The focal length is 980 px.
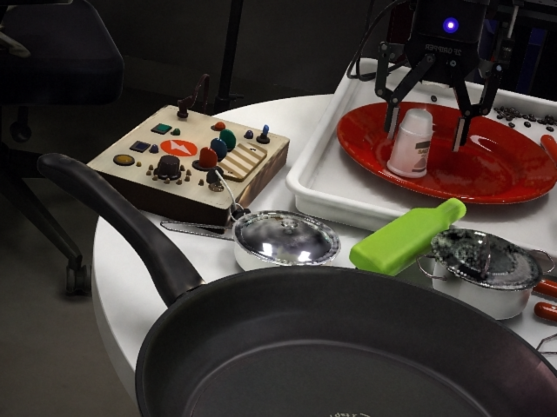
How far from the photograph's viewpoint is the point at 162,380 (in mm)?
697

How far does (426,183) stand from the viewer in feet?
3.580

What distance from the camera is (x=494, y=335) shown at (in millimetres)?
770

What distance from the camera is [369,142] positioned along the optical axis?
1.157 meters

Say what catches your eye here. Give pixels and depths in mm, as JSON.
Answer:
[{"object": "small shaker bottle", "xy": [417, 145], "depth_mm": 1083}, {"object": "metal container", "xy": [488, 299], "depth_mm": 862}, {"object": "wooden toy board", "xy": [160, 161], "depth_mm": 957}, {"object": "metal cookware", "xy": [497, 263], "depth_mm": 888}]

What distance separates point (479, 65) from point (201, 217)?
1.184ft

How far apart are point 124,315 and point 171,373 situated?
10.6 centimetres

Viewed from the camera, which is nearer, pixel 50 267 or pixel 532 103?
pixel 532 103

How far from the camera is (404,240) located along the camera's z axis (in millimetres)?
905

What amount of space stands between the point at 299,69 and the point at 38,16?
3.515 ft

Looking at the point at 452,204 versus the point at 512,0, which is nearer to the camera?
the point at 452,204

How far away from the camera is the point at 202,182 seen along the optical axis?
0.959 m

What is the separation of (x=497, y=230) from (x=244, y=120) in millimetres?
341

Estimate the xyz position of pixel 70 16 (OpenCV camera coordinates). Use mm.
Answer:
(-457, -421, 2155)

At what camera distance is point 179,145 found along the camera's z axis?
103.0cm

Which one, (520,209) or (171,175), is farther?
(520,209)

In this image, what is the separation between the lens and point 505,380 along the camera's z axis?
758mm

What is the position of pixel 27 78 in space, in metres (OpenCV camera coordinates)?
(-0.487, -0.252, 1.905)
